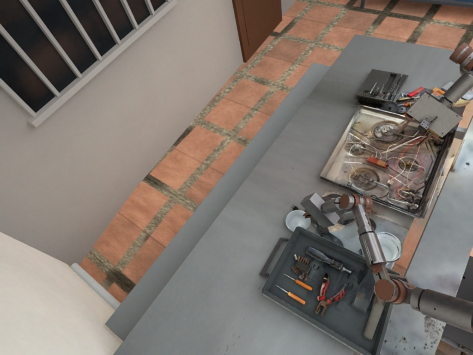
### Does the dark grey tool case seen at column 383, row 82 fit in 40 centimetres of space side to side? (Y/N)
Y

### Nearer to camera: the beige-brown bar seen at column 371, row 326, or the dark grey tool case seen at column 383, row 82?
the beige-brown bar

### What's the length of the vector from the screwdriver seen at column 336, row 265 to the dark grey tool case seen at column 383, row 82?
about 114.8 centimetres

### depth from camera for the screwdriver seen at column 336, row 265
about 118.7 centimetres

